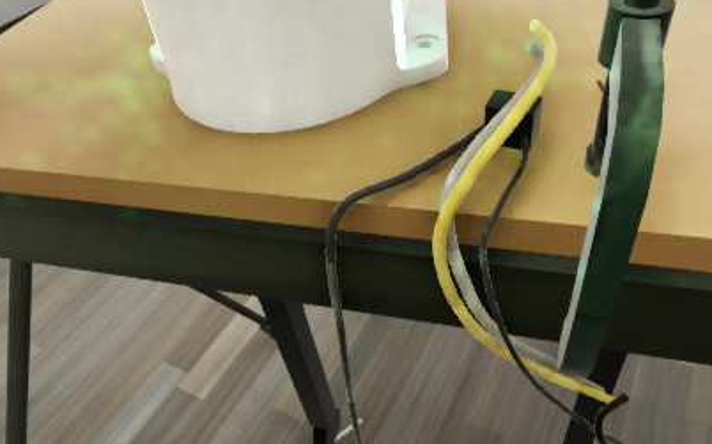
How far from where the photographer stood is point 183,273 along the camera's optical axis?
311 mm

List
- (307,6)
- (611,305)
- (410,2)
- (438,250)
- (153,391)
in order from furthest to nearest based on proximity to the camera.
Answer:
(153,391) > (410,2) > (307,6) > (438,250) > (611,305)

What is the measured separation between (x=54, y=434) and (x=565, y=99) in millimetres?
1125

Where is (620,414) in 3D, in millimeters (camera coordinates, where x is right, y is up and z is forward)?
(458, -334, 932)

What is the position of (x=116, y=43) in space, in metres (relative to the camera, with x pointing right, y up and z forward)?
(-0.164, 0.123, 0.394)

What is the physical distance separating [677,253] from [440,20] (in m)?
0.195

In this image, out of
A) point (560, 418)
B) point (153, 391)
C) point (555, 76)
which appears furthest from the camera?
point (153, 391)

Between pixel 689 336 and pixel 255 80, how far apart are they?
0.754 feet

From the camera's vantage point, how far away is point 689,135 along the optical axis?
0.800 feet

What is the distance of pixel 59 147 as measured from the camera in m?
0.310

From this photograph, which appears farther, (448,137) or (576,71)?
(576,71)

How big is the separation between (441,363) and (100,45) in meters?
0.837

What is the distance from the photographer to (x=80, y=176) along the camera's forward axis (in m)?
0.290

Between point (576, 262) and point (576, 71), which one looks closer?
point (576, 262)

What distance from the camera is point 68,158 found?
302 mm

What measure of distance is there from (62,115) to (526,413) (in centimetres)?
87.7

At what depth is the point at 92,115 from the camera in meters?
0.329

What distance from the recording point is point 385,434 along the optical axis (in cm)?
96.9

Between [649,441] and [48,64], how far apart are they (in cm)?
97.9

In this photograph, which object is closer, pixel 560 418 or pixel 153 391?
pixel 560 418

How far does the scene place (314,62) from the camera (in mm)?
275

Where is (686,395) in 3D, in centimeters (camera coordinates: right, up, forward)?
(57.9, -30.4, 94.0)

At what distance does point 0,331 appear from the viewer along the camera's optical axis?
4.140 ft
